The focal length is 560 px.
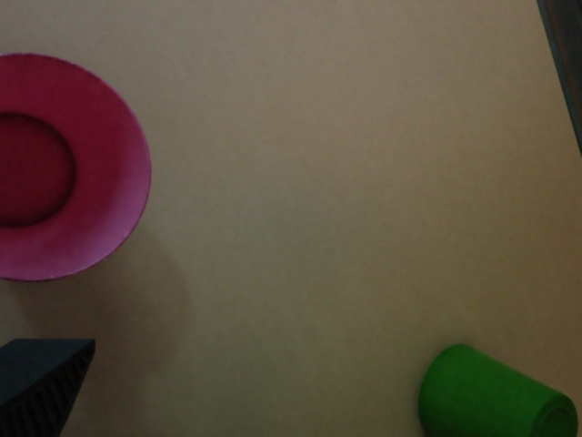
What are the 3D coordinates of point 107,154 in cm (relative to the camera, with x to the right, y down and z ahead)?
(-7.7, -2.7, 23.3)

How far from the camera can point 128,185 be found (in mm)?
219

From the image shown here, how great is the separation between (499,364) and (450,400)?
0.144 feet

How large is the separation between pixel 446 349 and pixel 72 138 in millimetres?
300

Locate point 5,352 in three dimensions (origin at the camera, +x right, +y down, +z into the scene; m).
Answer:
(-0.086, 0.041, 0.168)

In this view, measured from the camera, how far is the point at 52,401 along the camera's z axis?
0.155 m

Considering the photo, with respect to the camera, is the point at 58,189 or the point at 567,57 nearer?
the point at 58,189

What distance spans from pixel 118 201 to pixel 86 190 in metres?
0.039

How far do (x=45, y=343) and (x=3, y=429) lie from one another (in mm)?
47

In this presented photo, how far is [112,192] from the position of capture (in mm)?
230

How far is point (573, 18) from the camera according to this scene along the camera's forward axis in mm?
451

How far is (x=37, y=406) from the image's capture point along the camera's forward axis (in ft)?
0.479

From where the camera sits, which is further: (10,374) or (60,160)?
(60,160)

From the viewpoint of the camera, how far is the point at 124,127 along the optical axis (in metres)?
0.211

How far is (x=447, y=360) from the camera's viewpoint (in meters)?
0.403

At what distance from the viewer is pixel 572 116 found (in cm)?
49.8

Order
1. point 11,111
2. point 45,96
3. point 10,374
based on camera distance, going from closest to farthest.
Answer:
1. point 10,374
2. point 45,96
3. point 11,111

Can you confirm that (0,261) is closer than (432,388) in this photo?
Yes

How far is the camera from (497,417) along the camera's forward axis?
35.7 cm

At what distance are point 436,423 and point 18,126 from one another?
0.326 metres

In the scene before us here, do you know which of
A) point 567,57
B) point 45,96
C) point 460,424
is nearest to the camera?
point 45,96

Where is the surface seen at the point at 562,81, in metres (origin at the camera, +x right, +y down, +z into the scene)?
(0.238, -0.120, 0.487)

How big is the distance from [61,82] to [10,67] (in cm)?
1.9
